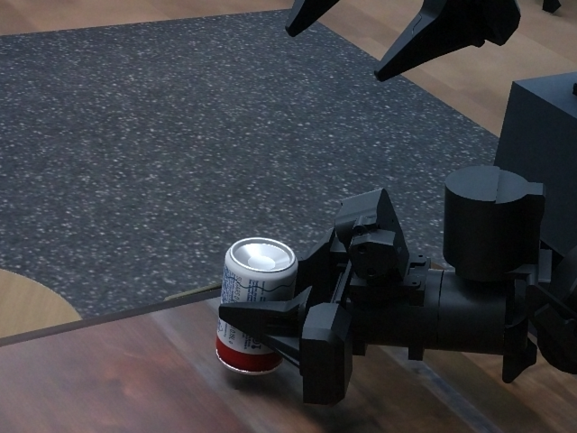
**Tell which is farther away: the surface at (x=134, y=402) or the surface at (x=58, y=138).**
the surface at (x=58, y=138)

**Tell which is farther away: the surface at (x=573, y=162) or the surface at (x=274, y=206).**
the surface at (x=274, y=206)

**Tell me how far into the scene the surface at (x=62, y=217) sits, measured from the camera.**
~261 cm

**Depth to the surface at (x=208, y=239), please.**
~261 cm

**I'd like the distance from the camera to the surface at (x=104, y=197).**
~271 cm

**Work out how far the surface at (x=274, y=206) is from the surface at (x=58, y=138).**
~51 cm

